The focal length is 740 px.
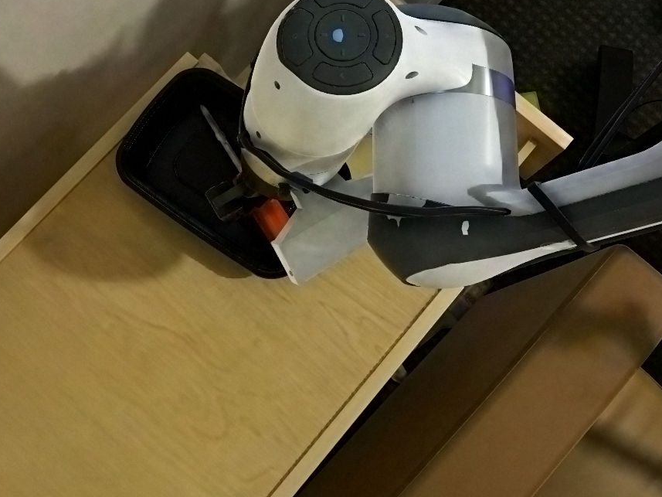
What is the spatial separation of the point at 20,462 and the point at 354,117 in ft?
1.66

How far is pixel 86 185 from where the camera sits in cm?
76.5

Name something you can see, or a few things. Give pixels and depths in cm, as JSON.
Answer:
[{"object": "sofa", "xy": [531, 397], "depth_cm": 79.8}]

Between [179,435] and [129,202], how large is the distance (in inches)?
9.57

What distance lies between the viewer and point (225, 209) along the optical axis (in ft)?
2.10

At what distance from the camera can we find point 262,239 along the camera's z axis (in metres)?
0.77

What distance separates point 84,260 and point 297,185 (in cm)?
35.6

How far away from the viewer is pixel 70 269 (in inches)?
29.46

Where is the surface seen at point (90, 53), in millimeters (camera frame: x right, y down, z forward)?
(-272, -220, 822)

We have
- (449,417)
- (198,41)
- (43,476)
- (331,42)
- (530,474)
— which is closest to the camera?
(331,42)

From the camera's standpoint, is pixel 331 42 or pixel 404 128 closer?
pixel 331 42

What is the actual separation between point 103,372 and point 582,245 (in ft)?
1.62

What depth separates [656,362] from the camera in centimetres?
153.3

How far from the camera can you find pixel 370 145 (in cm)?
99.2

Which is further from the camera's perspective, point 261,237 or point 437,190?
point 261,237

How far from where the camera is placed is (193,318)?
75.0 centimetres

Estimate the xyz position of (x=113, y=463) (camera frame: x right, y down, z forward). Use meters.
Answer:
(-0.211, 0.209, 0.719)

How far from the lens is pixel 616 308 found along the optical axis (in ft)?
2.70
